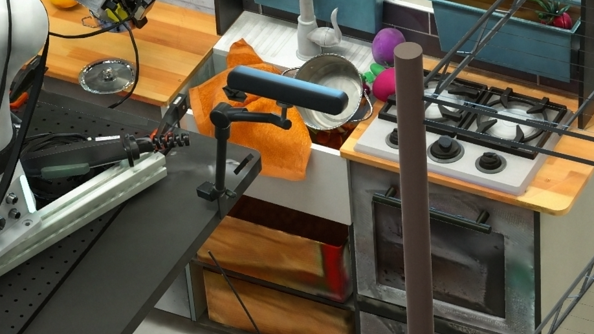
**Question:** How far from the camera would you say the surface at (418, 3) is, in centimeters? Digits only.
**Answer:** 553

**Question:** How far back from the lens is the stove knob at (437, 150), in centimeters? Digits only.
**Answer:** 419

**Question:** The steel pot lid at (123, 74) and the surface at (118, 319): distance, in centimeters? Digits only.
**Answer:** 76

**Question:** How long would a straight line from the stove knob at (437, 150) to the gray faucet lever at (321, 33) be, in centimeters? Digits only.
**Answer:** 34

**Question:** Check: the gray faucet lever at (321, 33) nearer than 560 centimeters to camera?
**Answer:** yes

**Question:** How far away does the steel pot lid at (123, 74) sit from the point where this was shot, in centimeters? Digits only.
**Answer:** 444

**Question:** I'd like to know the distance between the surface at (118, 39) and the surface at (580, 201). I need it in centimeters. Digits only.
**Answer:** 85

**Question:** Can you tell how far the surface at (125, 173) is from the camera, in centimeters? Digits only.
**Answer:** 395

